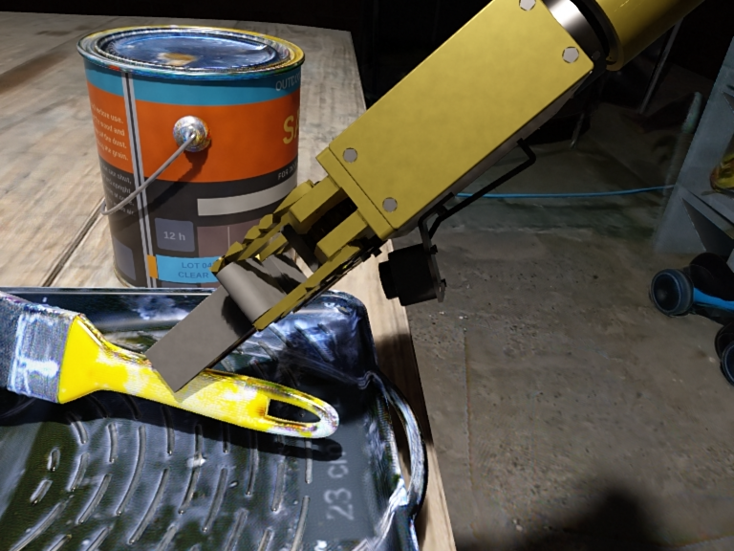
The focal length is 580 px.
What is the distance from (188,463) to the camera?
27.8 cm

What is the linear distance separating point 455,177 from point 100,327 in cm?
26.2

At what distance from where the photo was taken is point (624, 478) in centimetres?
120.7

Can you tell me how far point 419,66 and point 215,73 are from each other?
19.1 cm

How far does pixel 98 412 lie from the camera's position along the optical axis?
1.002 ft

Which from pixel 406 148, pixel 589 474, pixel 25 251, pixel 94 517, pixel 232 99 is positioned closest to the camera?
pixel 406 148

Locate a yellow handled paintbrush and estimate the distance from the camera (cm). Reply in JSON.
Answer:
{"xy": [66, 345], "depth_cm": 28.1}

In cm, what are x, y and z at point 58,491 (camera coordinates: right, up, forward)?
(-14.0, -9.8, 26.5)

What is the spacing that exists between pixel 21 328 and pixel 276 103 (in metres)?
0.21

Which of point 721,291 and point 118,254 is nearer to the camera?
point 118,254

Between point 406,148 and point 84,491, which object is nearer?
point 406,148

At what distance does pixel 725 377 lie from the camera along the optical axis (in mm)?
1514

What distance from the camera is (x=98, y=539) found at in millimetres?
243

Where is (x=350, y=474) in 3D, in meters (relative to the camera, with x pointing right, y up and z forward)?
(-0.008, -0.095, 0.277)

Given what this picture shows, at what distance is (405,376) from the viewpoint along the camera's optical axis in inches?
15.63

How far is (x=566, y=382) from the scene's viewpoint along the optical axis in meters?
1.45

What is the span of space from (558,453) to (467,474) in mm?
218

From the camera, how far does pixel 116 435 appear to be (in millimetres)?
291
